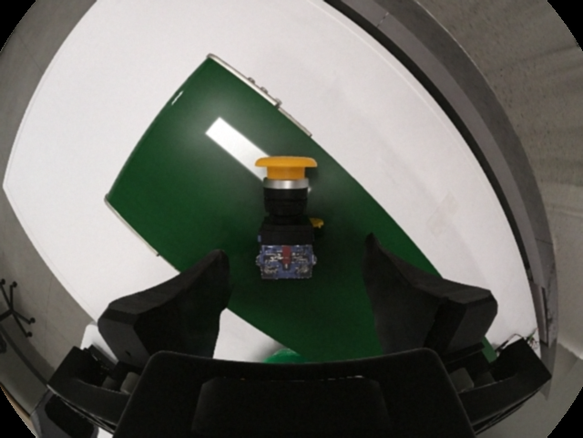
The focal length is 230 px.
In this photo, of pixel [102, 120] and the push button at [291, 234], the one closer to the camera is the push button at [291, 234].
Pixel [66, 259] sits 8.8 inches from the camera.
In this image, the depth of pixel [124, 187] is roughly 6.0 inches.
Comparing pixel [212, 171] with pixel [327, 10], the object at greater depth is pixel [327, 10].
